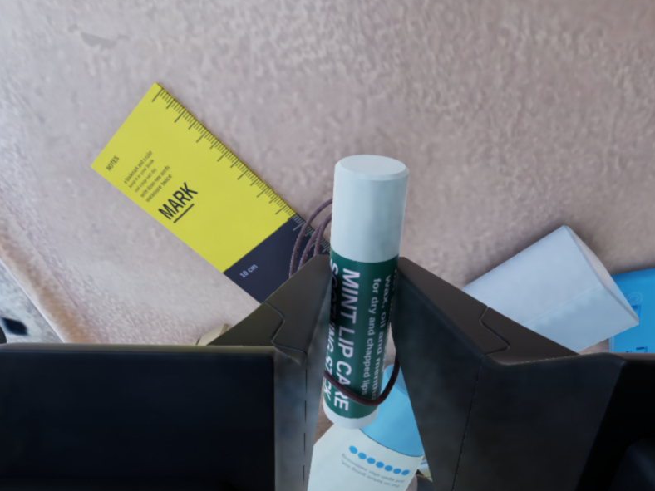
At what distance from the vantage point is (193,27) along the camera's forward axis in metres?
0.131

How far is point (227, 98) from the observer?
0.143 m

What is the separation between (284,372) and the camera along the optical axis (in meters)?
0.042

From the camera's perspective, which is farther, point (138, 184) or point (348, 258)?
point (138, 184)

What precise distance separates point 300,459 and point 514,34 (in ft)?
0.410

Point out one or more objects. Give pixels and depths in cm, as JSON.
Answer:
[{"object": "thin dark cord", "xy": [368, 402], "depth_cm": 10.8}]

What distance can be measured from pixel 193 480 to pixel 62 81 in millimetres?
158

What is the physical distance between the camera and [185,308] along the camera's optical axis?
0.687 feet

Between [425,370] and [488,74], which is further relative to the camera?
[488,74]

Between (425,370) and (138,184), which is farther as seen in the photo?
(138,184)

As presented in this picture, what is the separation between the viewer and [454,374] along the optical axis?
7.0 cm

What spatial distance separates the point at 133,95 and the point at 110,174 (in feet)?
0.120

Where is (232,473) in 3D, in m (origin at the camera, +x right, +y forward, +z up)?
(-0.009, 0.041, -0.022)

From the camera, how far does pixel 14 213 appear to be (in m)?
0.188

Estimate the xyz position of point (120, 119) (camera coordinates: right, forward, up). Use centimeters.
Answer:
(-7.7, 15.3, 4.8)

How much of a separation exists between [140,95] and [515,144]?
0.133 metres

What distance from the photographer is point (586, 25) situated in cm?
11.5

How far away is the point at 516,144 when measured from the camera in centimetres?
13.8
